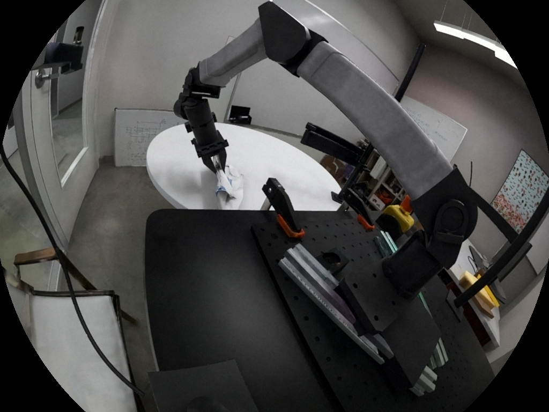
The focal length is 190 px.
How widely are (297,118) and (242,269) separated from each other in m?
2.166

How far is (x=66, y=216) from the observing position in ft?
2.290

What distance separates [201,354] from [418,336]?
9.93 inches

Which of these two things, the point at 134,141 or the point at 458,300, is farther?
the point at 134,141

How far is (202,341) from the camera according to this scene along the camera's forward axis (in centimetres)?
12.8

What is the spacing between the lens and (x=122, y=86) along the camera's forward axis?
103.4 centimetres

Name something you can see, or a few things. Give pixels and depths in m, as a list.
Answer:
- emergency stop box [396,227]: 0.397 m

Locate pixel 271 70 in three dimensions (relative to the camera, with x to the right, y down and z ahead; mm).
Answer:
(-34, -1307, 1542)

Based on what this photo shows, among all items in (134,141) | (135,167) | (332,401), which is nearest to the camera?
(332,401)

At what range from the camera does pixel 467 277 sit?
587 millimetres

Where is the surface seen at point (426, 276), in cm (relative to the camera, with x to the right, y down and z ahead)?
(16.7, 7.7, 15.5)

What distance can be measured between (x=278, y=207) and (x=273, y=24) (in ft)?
0.862

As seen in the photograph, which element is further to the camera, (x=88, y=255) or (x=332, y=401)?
(x=88, y=255)

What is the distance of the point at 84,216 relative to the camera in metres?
0.899

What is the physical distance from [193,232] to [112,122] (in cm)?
184.1

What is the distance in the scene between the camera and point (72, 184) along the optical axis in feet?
2.554

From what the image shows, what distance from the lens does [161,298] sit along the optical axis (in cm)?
14.2

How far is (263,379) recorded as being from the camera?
118 millimetres
